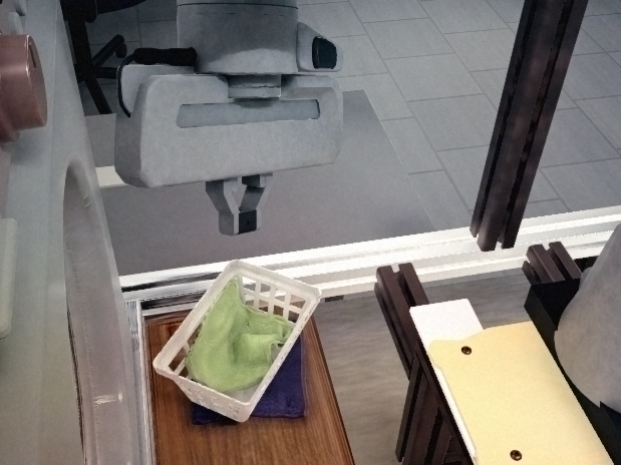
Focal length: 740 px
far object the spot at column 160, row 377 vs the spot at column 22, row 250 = The spot at column 160, row 377.
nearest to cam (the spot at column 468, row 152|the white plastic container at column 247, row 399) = The white plastic container at column 247, row 399.
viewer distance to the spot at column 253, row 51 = 20 inches.
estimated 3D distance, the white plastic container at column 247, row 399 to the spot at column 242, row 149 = 10 inches.
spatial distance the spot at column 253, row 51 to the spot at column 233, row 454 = 14 inches.
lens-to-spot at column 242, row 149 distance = 21 inches.
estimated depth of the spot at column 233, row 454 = 26 inches.
